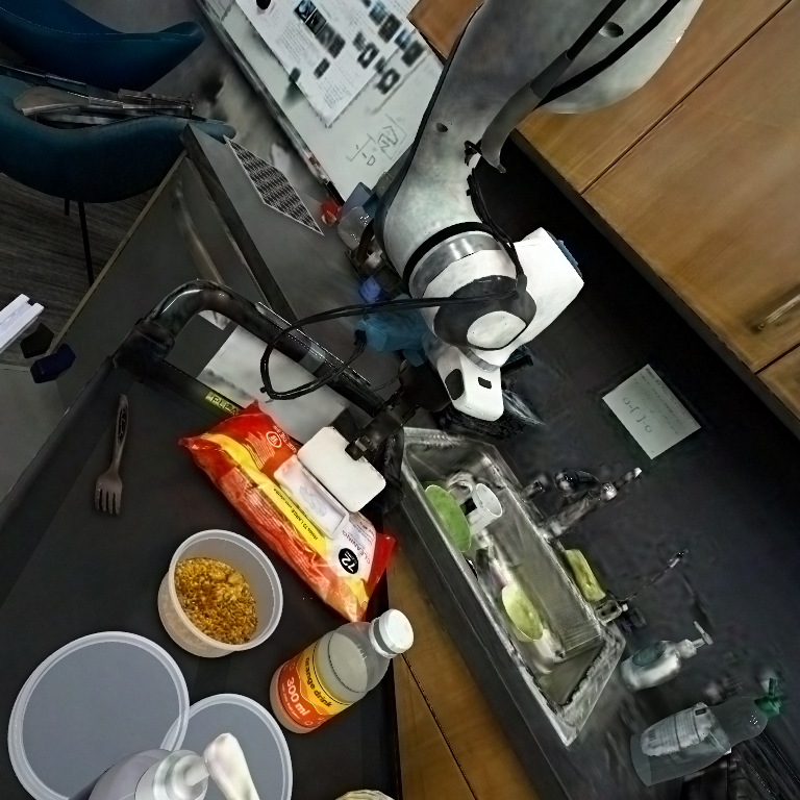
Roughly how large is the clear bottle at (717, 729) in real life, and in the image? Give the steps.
True span ≈ 23.5 cm
Opposite edges: (633, 763), (783, 703)
Span in pixels = √((783 - 633)² + (763 - 703)²) = 162 px
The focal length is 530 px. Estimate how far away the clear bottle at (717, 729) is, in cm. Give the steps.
Depth = focal length · true span / span in pixels = 530 · 23.5 / 162 = 76.9 cm
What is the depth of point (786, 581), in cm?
104.2
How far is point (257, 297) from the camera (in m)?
1.020
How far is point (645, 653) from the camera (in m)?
0.990
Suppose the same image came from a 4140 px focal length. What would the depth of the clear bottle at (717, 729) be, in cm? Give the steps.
Depth = focal length · true span / span in pixels = 4140 · 23.5 / 162 = 600.6 cm
